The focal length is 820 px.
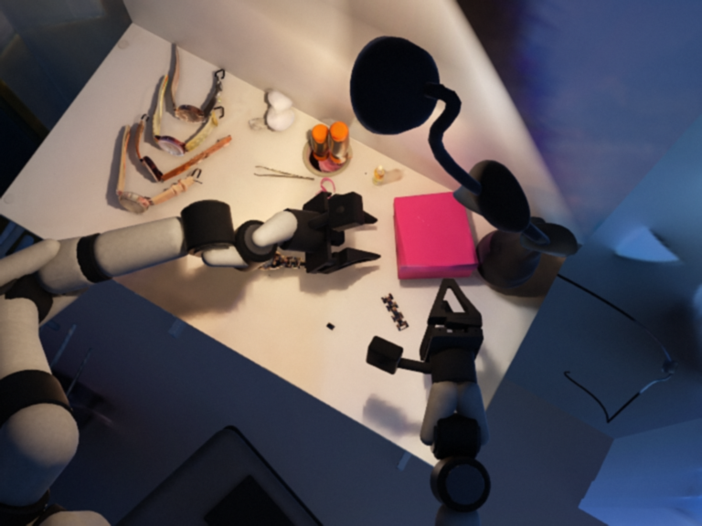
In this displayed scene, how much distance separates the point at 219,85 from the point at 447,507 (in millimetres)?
713

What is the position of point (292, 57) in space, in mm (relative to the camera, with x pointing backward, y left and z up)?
(-1123, 81, 283)

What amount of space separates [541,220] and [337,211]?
25.5cm

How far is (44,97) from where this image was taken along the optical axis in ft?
6.65

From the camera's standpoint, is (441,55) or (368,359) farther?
(368,359)

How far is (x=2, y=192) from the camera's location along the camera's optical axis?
1.84m

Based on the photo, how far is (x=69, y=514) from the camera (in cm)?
89.3

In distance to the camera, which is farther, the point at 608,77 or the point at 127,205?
the point at 127,205

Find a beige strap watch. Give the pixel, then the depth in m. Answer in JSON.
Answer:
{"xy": [136, 205], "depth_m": 1.196}

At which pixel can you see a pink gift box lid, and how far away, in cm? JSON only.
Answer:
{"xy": [434, 240], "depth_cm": 113.8}

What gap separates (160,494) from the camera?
6.485 feet

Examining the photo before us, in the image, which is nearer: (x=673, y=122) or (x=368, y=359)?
(x=673, y=122)

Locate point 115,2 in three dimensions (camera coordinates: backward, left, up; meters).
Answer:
(-1.363, 0.392, 0.435)

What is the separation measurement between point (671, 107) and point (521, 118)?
0.20 meters

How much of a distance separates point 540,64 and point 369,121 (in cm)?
21.6

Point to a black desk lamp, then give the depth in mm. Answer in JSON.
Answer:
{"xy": [394, 76], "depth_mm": 710}

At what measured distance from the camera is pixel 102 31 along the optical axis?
4.984ft

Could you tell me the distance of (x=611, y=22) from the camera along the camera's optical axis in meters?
0.72

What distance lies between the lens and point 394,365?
3.384 feet

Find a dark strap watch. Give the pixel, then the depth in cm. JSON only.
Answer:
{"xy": [181, 112], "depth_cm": 124.3}

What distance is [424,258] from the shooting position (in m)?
1.13
